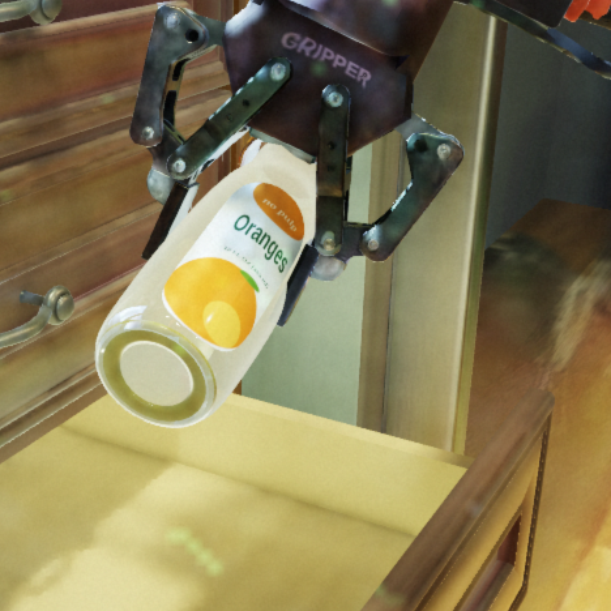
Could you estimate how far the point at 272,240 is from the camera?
491mm

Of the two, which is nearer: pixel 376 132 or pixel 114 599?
pixel 376 132

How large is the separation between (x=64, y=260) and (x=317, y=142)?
25.8 cm

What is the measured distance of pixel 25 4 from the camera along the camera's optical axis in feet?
1.825

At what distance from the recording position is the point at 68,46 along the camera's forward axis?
2.073 ft

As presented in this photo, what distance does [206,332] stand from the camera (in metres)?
0.441

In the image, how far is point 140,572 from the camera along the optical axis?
745 mm

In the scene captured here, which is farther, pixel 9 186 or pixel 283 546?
pixel 283 546

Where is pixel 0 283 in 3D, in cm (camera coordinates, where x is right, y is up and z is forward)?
(-16.8, 1.2, 63.6)

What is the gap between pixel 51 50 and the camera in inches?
24.39

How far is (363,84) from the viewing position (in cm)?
47.6

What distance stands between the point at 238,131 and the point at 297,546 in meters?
0.380

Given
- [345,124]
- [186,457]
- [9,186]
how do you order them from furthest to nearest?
[186,457], [9,186], [345,124]

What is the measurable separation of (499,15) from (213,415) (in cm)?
44.7

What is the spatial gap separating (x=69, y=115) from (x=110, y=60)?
4.4 cm

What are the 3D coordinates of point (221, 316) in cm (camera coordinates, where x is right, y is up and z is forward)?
(-3.2, -0.4, 44.9)

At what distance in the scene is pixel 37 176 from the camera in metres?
0.631

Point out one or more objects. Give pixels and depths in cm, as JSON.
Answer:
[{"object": "juice bottle", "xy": [192, 295], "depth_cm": 44.7}]
